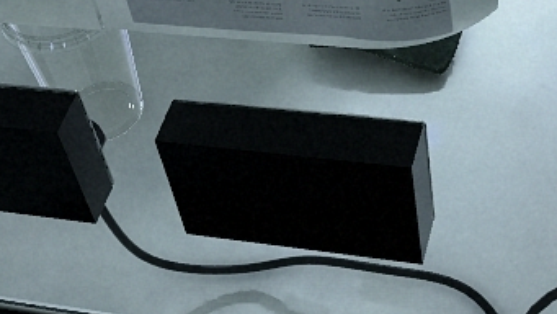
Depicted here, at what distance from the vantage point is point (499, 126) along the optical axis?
983mm

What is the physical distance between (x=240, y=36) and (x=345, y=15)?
6.2 cm

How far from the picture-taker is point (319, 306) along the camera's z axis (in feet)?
2.938

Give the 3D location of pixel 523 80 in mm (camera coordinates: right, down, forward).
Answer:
(198, -61, 1012)

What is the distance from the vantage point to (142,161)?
40.11 inches

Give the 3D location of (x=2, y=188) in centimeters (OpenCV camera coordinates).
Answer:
(-17.1, 2.0, 76.1)

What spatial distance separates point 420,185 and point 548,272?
253 millimetres

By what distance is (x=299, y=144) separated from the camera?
66.3 cm

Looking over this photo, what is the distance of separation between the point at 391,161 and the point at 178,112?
0.127 meters

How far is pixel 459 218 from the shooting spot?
92.9cm

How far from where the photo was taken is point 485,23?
106.3 centimetres

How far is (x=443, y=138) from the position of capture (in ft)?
3.230

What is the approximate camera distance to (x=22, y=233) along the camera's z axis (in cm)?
98.7

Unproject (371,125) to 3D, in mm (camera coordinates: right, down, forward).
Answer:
(50, -17, 665)

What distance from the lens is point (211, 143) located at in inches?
26.55
